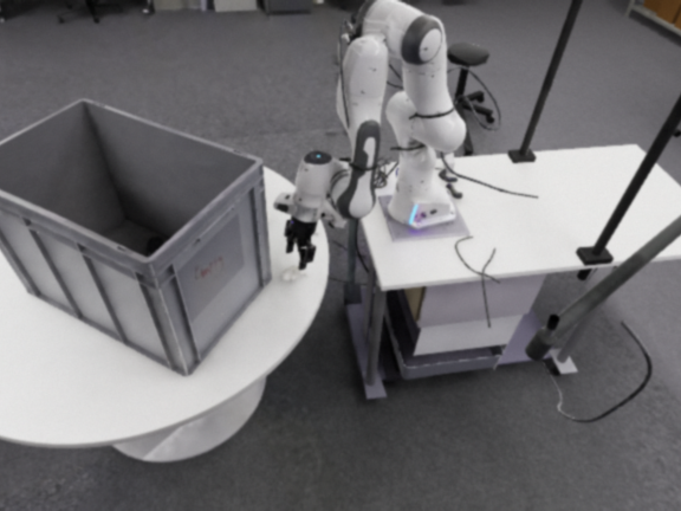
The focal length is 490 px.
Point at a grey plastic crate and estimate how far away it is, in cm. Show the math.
Position in the image: (80, 186)
Edge pixels: (63, 310), (163, 125)
Size in pixels = √((163 − 63)² + (310 − 125)²) = 210 px
Real size ≈ 58.4 cm
Depth = focal length × real size / size in pixels = 490 × 58.4 / 210 = 136.3 cm
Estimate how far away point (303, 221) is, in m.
1.31
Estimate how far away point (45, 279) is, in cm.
128.9
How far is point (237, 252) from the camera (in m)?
1.23
